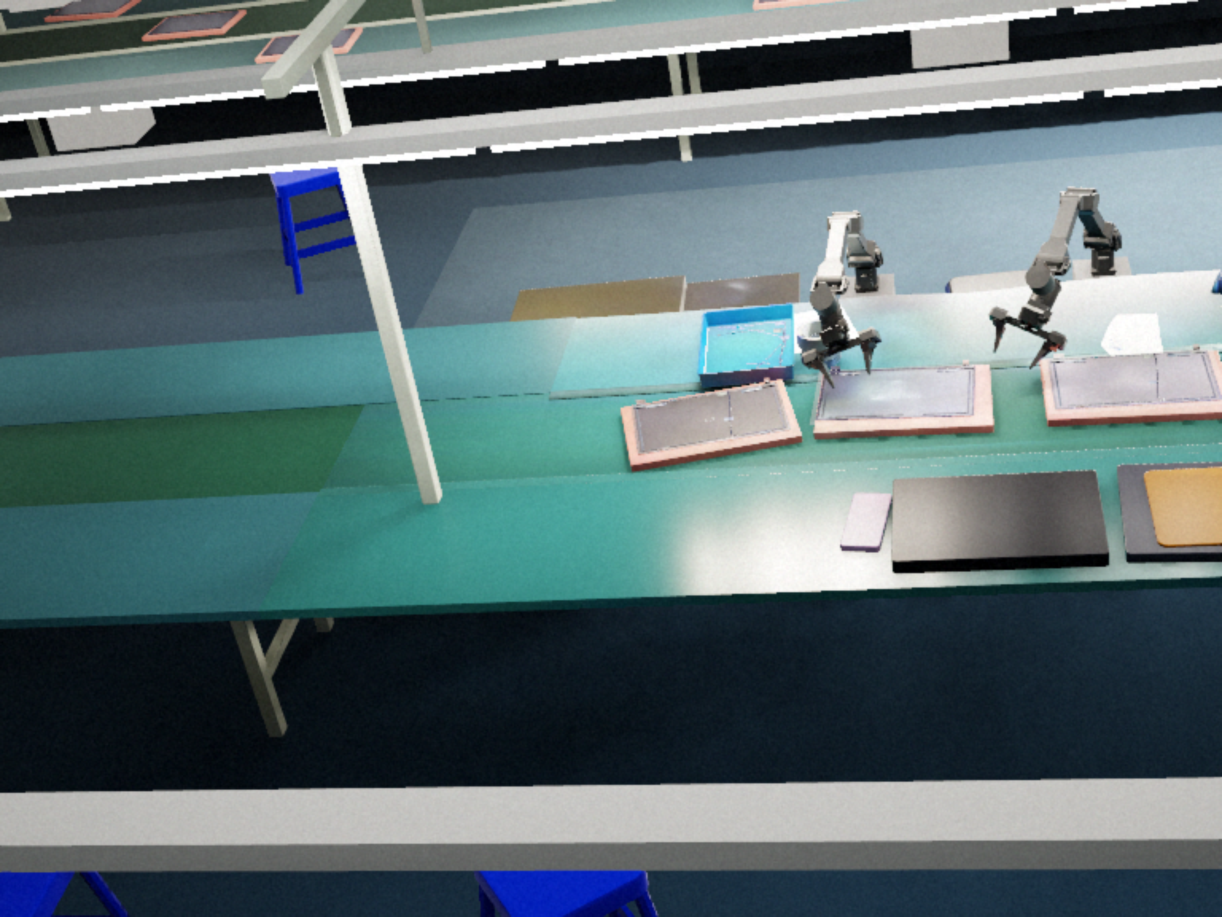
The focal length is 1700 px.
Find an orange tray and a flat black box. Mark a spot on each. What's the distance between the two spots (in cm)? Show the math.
Orange tray: pixel (961, 425), depth ≈ 388.2 cm
Flat black box: pixel (976, 538), depth ≈ 348.6 cm
Offset in the image plane ≈ 24.4 cm
Depth offset = 388.2 - 348.6 = 39.6 cm
Straight-line distance = √(offset in the image plane² + depth offset²) = √(24.4² + 39.6²) = 46.5 cm
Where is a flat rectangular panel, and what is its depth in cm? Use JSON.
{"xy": [1189, 378], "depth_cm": 390.2}
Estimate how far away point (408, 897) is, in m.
3.95
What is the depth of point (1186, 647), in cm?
426.7
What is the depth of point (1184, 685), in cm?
415.0
